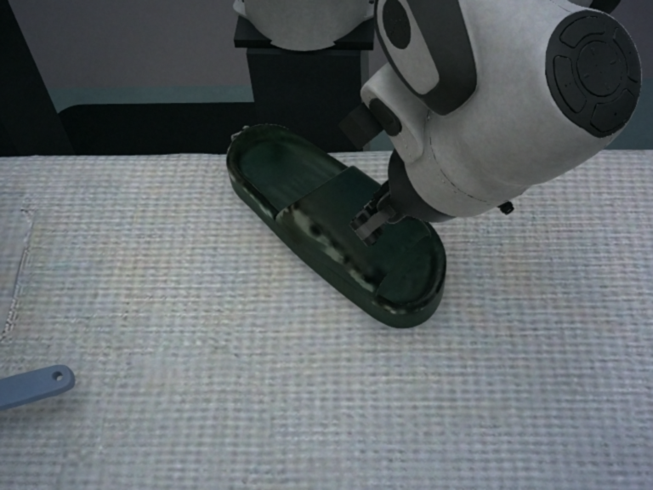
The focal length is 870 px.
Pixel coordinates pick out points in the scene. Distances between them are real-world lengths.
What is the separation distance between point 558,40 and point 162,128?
1381mm

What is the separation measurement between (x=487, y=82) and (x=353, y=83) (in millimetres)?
588

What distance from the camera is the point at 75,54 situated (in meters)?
2.15

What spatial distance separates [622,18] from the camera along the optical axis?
2.12 metres

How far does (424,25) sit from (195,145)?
1.27 metres

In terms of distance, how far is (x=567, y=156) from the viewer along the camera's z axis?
51.1 centimetres

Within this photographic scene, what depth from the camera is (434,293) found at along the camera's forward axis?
81.5 cm

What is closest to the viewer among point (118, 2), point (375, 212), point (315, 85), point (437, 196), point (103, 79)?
point (437, 196)

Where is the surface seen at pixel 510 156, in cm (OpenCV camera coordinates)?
(11.2, -5.3, 52.9)

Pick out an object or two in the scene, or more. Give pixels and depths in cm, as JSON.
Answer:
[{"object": "blue-grey utensil", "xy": [16, 390], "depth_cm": 76.3}]

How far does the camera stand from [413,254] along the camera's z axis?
85.1 cm

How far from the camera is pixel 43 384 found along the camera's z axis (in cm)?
76.5

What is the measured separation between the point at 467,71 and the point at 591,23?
2.93 inches

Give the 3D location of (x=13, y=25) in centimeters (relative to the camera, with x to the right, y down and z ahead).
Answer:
(-44.2, -30.9, 123.0)

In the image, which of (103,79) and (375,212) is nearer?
(375,212)

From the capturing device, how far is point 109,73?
6.915ft

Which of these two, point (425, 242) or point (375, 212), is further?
point (425, 242)

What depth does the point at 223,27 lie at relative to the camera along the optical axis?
2.18 meters
